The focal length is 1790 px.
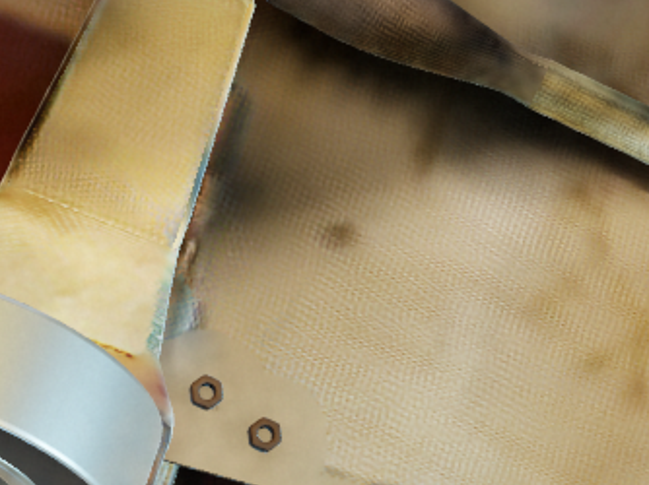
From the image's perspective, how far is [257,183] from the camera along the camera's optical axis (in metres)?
0.469

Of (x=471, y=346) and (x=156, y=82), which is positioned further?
(x=471, y=346)

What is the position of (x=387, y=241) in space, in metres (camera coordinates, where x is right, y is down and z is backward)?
(0.017, 0.000, -0.472)

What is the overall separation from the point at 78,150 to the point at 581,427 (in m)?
0.159

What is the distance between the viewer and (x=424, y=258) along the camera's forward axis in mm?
473

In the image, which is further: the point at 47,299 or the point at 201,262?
the point at 201,262

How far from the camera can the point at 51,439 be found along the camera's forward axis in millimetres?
262

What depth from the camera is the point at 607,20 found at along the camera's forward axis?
1.646 feet

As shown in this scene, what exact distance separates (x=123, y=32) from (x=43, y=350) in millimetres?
149

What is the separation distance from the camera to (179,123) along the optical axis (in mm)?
397

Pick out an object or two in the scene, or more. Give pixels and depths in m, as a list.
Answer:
- ball bearing (57, 451): 0.262 m
- gas torch (447, 35): 0.463 m

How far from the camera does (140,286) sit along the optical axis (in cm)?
37.5

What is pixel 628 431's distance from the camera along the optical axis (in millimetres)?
469

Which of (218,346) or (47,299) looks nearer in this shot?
(47,299)

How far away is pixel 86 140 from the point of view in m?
0.392

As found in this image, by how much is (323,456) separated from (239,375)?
0.029 metres

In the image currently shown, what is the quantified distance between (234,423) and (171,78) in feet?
0.322

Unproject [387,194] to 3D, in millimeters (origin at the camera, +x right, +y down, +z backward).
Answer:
(17, -13, -476)
